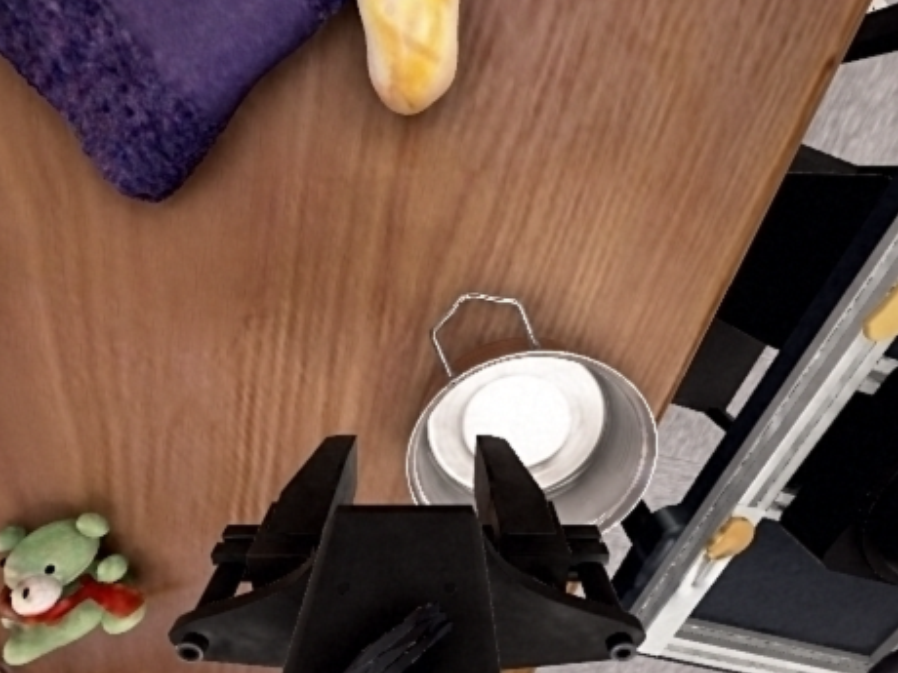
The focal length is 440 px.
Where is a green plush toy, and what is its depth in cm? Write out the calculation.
Position in the image: (65, 609)
Edges: (43, 526), (78, 637)
Span in the image = √((78 − 43)² + (637 − 526)²) = 116 px
Real span ≈ 5.5 cm
Depth = focal length × real span / span in the image = 440 × 5.5 / 116 = 20.9 cm
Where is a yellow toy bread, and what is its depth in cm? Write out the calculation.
Position in the image: (408, 84)
Edges: (367, 47), (456, 47)
Span in the image = 456 − 367 = 89 px
Real span ≈ 2.7 cm
Depth = focal length × real span / span in the image = 440 × 2.7 / 89 = 13.3 cm
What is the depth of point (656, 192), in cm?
16.7
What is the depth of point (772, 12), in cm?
14.7
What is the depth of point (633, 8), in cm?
14.5
